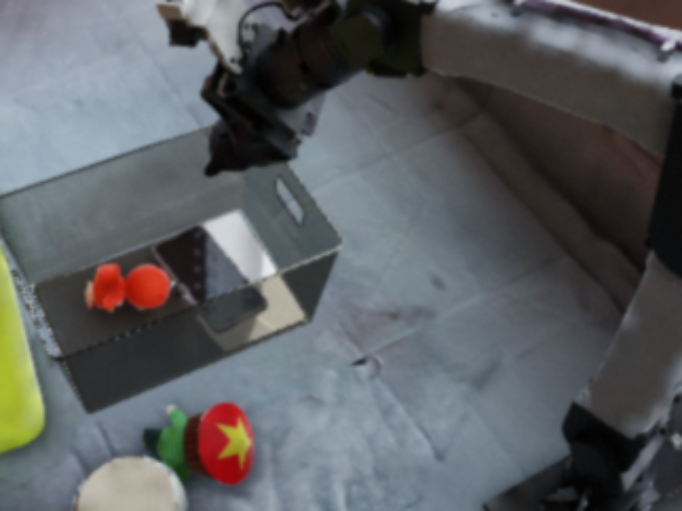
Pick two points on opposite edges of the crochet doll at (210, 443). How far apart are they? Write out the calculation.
Actual size ≈ 10.6 cm
Opposite edges: (143, 443), (252, 443)
Size in the image = 252 - 143 = 109 px
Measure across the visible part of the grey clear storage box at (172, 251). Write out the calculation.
Actual size ≈ 31.3 cm
Opposite edges: (27, 312), (310, 194)
Size in the image = √((310 - 27)² + (312 - 194)²) = 307 px
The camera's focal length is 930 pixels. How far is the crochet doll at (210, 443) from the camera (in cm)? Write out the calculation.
Distance = focal length × actual size / size in the image = 930 × 10.6 / 109 = 90.4 cm
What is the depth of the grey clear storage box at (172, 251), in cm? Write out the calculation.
Distance = focal length × actual size / size in the image = 930 × 31.3 / 307 = 94.8 cm
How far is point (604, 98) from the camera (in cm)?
54.9
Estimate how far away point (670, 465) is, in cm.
85.3
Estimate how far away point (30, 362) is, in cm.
93.6
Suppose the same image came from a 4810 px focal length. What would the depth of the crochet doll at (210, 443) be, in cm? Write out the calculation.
Distance = focal length × actual size / size in the image = 4810 × 10.6 / 109 = 467.8 cm
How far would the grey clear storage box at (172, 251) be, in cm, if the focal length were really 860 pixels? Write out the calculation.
Distance = focal length × actual size / size in the image = 860 × 31.3 / 307 = 87.7 cm
